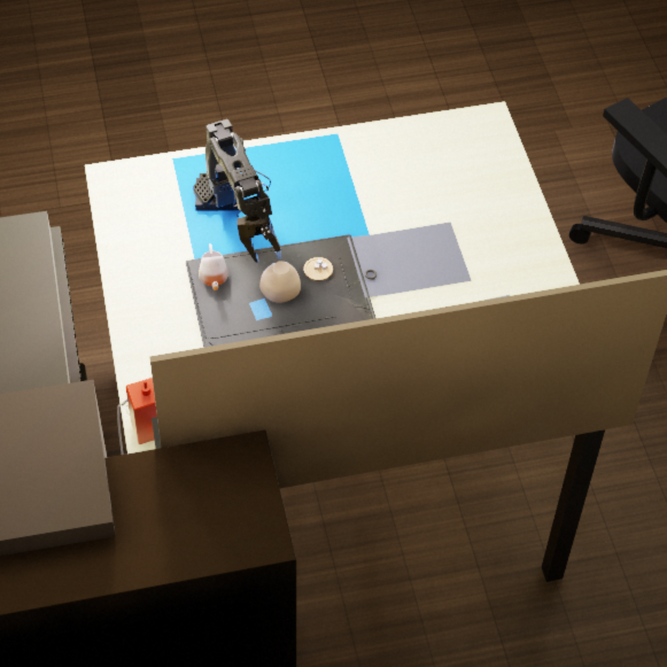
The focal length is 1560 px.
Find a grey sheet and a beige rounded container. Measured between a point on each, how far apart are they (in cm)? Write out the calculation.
Grey sheet: at (398, 260), depth: about 331.3 cm
Beige rounded container: at (278, 281), depth: about 320.2 cm
Gap in the image plane: about 25.9 cm
Depth gap = 331.3 - 320.2 = 11.1 cm
Distance = sqrt(gap in the image plane^2 + depth gap^2) = sqrt(25.9^2 + 11.1^2) = 28.2 cm
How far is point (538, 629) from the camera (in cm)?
359.3
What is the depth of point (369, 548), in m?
3.722
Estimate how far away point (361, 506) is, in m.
3.791
